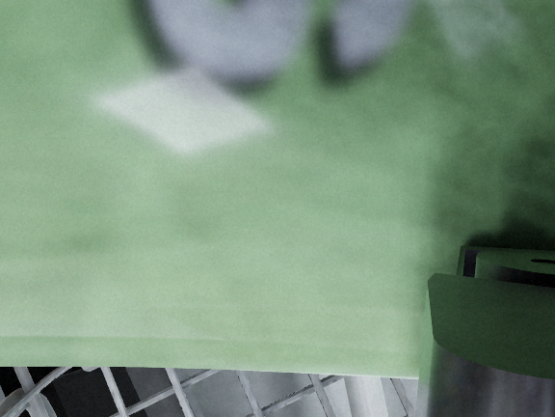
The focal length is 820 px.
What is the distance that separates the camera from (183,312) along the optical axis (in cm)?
8.5

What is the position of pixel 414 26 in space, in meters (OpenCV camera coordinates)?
(0.012, -0.016, 0.072)

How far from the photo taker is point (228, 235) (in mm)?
79

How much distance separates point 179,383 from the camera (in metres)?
0.317

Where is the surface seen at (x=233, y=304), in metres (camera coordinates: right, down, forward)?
(-0.004, 0.010, 0.084)

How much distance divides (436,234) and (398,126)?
1.1 centimetres

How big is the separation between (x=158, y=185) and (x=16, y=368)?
262mm

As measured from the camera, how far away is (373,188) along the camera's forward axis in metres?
0.077

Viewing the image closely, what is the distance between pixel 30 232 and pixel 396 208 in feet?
0.116

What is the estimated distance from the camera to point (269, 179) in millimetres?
76

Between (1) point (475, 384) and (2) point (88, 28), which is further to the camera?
(2) point (88, 28)

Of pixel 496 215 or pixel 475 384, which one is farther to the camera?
pixel 496 215

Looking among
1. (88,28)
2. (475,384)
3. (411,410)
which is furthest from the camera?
(411,410)

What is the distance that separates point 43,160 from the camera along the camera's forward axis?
76mm

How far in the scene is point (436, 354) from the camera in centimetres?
4.7

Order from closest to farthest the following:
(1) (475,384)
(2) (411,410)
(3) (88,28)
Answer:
(1) (475,384) < (3) (88,28) < (2) (411,410)

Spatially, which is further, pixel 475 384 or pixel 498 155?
pixel 498 155

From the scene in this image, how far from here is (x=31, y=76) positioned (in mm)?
73

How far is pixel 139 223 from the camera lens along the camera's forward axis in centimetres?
7.9

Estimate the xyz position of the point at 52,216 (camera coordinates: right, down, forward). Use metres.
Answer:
(-0.021, 0.001, 0.079)

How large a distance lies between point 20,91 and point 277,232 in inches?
1.04

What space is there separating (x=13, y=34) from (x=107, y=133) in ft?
0.038

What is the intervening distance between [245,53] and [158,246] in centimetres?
2.1
